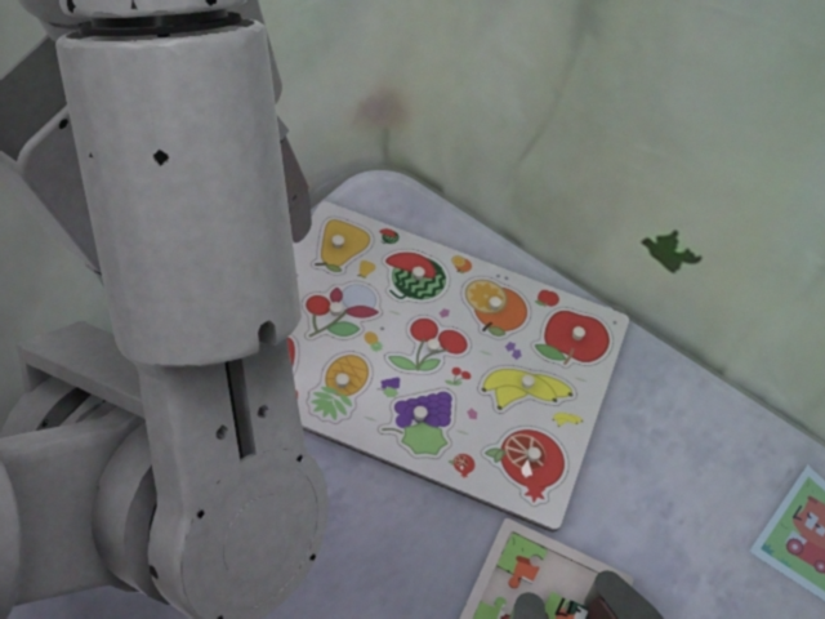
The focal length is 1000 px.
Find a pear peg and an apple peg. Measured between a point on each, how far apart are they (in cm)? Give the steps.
Pear peg: pixel (333, 237), depth ~ 88.0 cm
Apple peg: pixel (571, 343), depth ~ 86.8 cm
Gap in the image plane ~ 22.9 cm
Depth gap = 88.0 - 86.8 = 1.2 cm
Total distance = sqrt(gap in the image plane**2 + depth gap**2) = sqrt(22.9**2 + 1.2**2) = 22.9 cm
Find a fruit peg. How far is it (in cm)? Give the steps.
Location: (322, 314)
Opposite edges: (308, 317), (380, 305)
Apparent size = sqrt((380 - 308)**2 + (317 - 305)**2) = 73 px
Real size ~ 6.2 cm
Distance from the camera = focal length * real size / apparent size = 1000 * 6.2 / 73 = 84.9 cm
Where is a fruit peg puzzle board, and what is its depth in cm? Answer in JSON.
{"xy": [462, 378], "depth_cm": 82.8}
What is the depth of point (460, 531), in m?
0.758
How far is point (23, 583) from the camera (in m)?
0.417
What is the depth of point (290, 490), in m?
0.446
